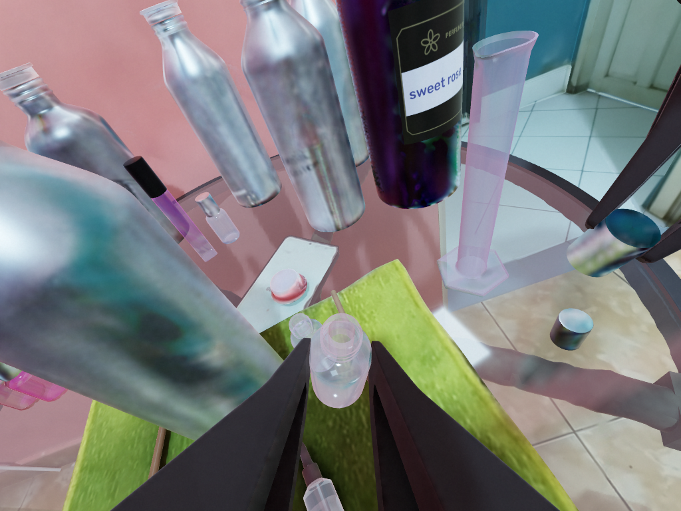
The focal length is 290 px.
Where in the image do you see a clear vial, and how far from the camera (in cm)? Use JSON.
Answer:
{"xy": [350, 354], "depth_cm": 9.3}

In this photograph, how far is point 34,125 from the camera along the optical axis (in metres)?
0.27

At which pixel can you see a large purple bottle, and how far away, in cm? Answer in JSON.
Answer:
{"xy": [415, 128], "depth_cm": 24.3}

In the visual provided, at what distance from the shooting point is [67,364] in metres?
0.09

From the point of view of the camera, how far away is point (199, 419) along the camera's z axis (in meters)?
0.13

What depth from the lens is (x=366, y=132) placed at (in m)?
0.27

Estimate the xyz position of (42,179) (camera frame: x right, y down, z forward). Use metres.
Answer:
(-0.083, -0.021, 0.082)

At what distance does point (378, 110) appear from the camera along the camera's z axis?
0.24 m

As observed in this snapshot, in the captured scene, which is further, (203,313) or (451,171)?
(451,171)

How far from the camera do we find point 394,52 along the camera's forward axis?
207 millimetres

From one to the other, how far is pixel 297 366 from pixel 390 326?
14.8cm

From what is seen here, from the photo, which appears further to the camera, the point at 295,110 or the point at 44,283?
the point at 295,110

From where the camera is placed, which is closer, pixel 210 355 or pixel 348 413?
pixel 210 355

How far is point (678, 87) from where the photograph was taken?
82mm

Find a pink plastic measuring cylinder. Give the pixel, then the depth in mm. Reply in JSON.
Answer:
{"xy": [485, 158], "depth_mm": 152}

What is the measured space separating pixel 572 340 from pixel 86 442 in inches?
13.49

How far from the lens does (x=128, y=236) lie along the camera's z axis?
9.3 centimetres

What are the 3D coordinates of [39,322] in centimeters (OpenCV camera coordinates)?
(-8.1, 1.8, 7.9)

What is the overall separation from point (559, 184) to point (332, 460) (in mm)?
301

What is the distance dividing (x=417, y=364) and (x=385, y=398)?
12.9 centimetres
